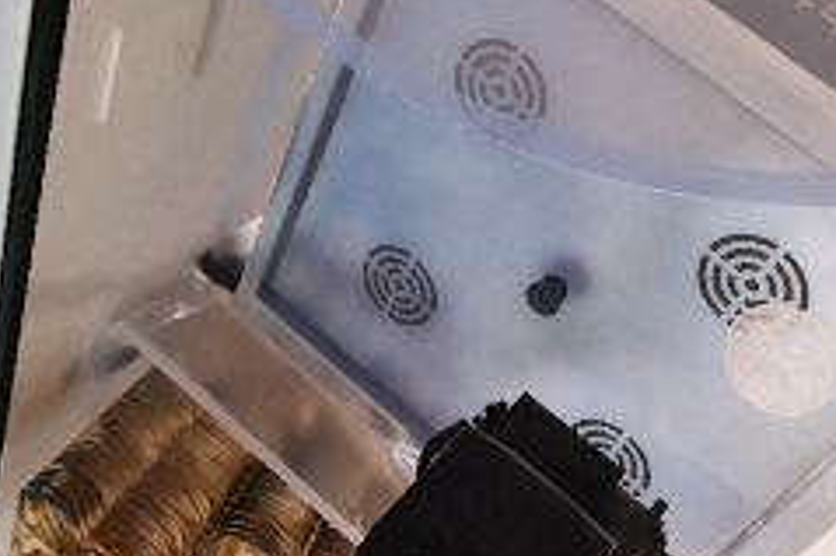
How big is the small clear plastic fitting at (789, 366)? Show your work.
Physical size ~ 7.3 cm
Edges: (738, 315), (825, 401)
Size in the image = sqrt((825 - 738)**2 + (401 - 315)**2) = 122 px
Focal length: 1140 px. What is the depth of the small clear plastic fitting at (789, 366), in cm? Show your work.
Distance = focal length * physical size / size in the image = 1140 * 7.3 / 122 = 68.2 cm
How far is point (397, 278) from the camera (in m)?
0.904
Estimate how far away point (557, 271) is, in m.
0.806
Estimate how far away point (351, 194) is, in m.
0.892
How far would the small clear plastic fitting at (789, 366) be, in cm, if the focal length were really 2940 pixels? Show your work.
Distance = focal length * physical size / size in the image = 2940 * 7.3 / 122 = 175.9 cm
